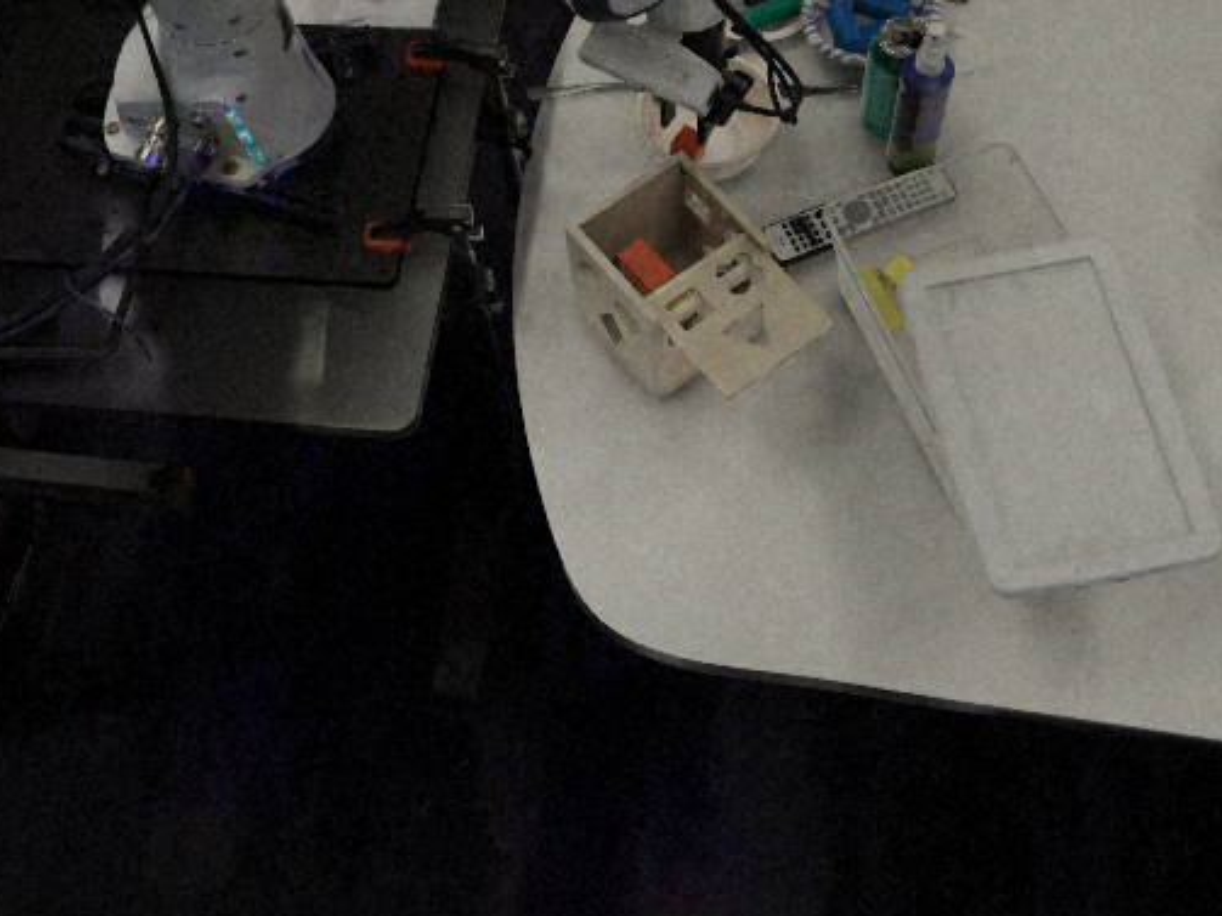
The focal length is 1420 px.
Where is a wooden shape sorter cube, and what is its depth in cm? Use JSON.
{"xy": [601, 283], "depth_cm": 135.0}
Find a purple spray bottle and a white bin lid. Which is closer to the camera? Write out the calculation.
Purple spray bottle: pixel (907, 127), depth ≈ 143.3 cm
White bin lid: pixel (1096, 397), depth ≈ 124.8 cm
Compare the depths: 124.8 < 143.3
Closer: white bin lid
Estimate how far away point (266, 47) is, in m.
1.24
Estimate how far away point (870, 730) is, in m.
2.04
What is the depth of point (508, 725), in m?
2.09
